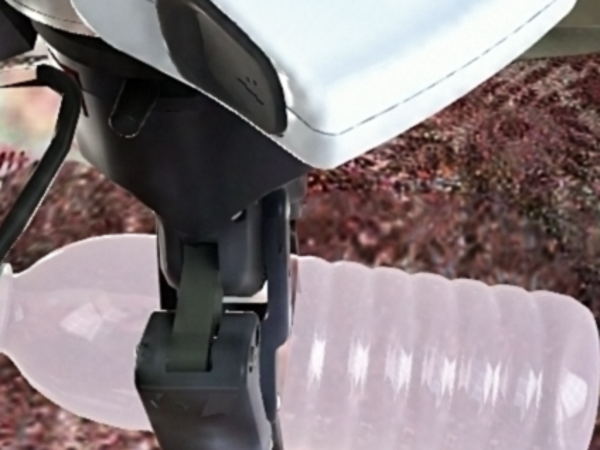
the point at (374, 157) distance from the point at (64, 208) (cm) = 12.7
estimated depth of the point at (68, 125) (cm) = 24.1
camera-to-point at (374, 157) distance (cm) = 49.3
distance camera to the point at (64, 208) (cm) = 47.7
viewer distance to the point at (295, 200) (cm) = 36.5
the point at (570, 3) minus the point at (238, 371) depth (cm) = -5.2
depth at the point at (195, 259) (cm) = 29.3
